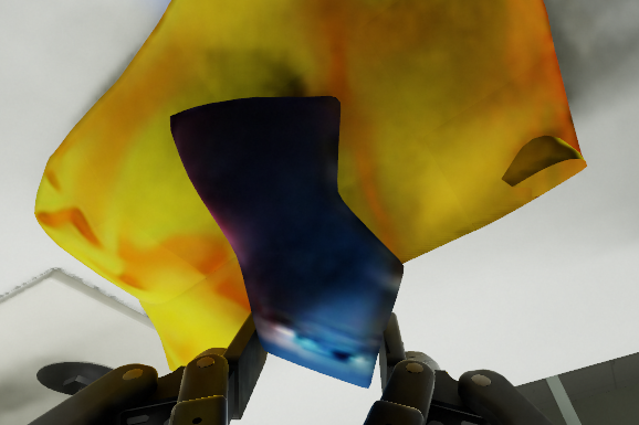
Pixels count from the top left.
Find the distance between the point at <76, 294> and the camera. Use millimetres.
214
Find the distance between the point at <22, 370> and the camera. Use millimetres.
262
how much do we translate the arm in the plane normal to the approach direction to target the point at <22, 370>
Use millimetres.
223 to the left and 79 down
quick check: the point at <76, 294> left or right of the tool tip
left
